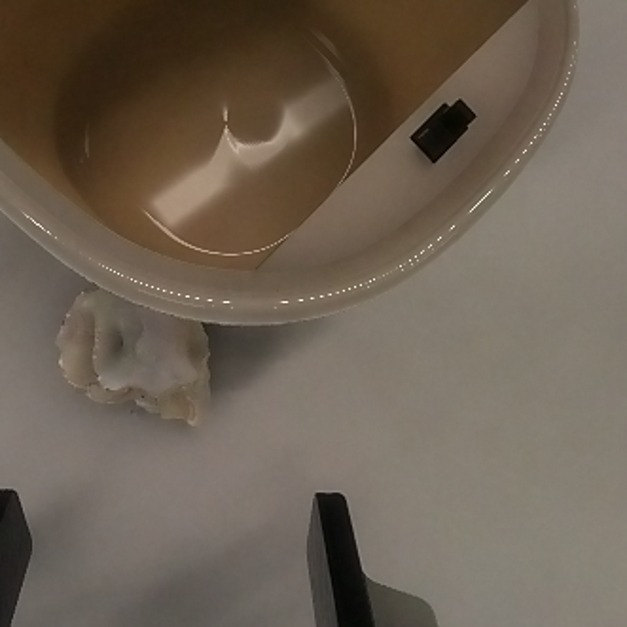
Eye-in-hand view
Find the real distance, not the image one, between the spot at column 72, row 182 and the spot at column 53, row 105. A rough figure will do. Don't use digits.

three centimetres

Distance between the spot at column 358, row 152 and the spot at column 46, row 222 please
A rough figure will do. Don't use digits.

seventeen centimetres

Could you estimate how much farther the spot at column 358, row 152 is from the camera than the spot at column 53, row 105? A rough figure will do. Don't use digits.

three centimetres

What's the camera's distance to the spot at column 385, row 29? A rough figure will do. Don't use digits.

nineteen centimetres

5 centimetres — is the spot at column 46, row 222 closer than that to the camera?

no

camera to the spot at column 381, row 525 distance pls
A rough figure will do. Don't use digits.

twenty-five centimetres

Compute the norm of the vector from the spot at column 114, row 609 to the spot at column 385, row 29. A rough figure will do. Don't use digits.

twenty-seven centimetres

